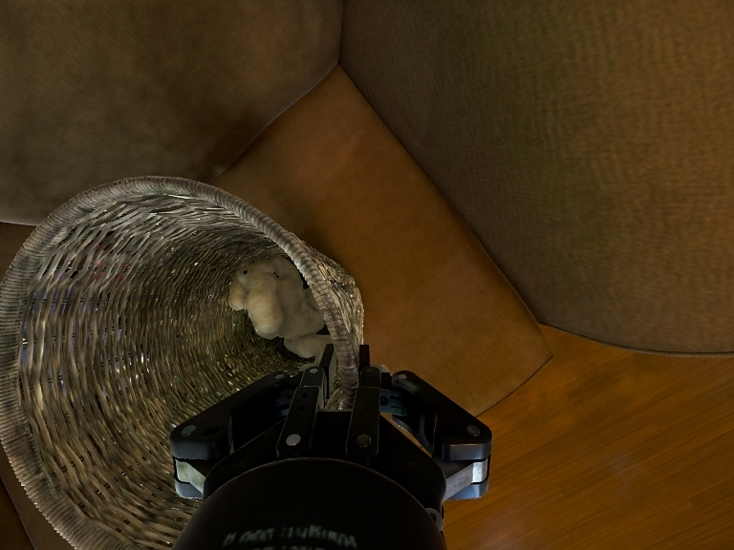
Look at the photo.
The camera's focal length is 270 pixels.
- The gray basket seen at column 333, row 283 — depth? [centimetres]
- Roughly 20.6 centimetres from the viewpoint.
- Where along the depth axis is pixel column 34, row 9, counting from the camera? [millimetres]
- The camera is 193 millimetres from pixel column 34, row 9.
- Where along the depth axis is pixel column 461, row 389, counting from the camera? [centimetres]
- Roughly 42.5 centimetres.
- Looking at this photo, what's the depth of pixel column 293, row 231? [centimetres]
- Close to 44.6 centimetres.
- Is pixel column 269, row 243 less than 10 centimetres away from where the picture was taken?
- no
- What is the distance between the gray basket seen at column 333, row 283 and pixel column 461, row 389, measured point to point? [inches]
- My estimate is 13.0 inches.
